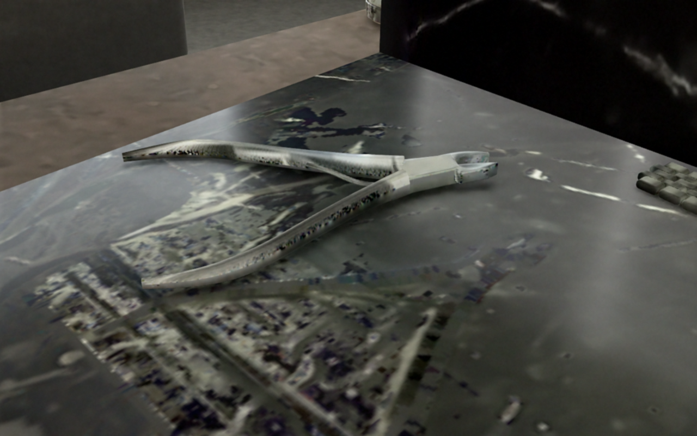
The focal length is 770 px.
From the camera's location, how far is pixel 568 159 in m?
0.229

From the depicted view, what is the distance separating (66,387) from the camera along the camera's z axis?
0.148 meters

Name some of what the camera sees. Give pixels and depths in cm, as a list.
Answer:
- steel nippers [409, 177]: 20.4 cm

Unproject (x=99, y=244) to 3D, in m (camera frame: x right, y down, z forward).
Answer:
(-0.061, 0.007, 0.188)

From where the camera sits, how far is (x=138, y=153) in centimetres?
22.1

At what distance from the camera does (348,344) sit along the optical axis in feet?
0.523

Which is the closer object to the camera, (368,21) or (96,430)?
(96,430)

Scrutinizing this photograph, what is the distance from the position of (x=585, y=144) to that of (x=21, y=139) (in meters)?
0.175

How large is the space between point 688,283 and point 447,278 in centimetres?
5.6

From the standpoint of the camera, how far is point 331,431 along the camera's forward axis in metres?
0.139

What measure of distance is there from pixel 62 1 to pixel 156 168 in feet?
0.590

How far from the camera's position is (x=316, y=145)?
0.235 meters

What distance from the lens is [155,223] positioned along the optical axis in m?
0.197

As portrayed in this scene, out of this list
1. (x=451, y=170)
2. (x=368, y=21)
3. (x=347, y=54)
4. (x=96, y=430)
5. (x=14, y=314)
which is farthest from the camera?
(x=368, y=21)

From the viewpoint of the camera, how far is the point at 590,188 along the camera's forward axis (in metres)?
0.215

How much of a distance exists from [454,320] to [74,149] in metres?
0.133

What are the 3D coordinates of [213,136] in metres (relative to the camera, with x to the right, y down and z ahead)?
(-0.042, -0.025, 0.239)

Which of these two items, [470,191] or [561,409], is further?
[470,191]
